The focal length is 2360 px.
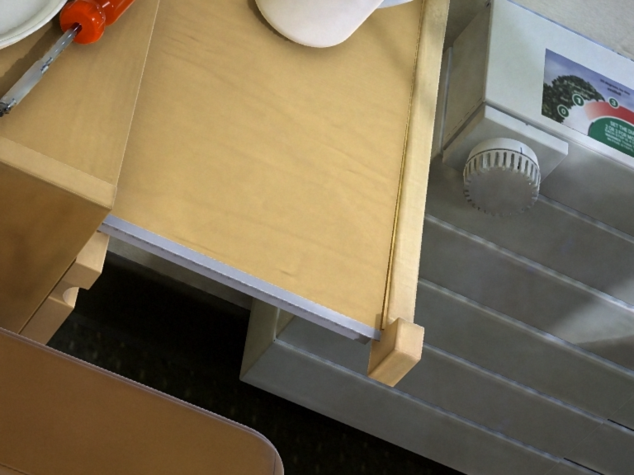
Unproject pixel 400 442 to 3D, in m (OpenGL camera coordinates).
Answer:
(0.077, -0.189, -2.172)

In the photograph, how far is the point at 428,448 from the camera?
2174 millimetres

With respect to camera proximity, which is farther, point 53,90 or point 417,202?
point 417,202

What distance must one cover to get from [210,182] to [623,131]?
0.487 meters

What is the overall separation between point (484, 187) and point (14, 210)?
52.0 centimetres

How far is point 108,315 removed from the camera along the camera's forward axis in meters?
2.275

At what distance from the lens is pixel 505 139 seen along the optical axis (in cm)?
183.8

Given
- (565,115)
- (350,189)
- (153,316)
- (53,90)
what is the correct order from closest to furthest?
(53,90)
(350,189)
(565,115)
(153,316)

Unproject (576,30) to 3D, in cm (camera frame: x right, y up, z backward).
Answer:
(21.3, 17.0, -193.1)

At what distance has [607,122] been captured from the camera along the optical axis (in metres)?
1.883

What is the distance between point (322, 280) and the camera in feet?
4.974

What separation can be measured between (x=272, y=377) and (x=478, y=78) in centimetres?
39.7

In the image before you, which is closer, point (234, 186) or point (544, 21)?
point (234, 186)

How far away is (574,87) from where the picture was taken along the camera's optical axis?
1887 millimetres

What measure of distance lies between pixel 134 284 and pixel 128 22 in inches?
29.59

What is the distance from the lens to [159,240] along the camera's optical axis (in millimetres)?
1469

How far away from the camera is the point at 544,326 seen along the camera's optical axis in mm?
2025
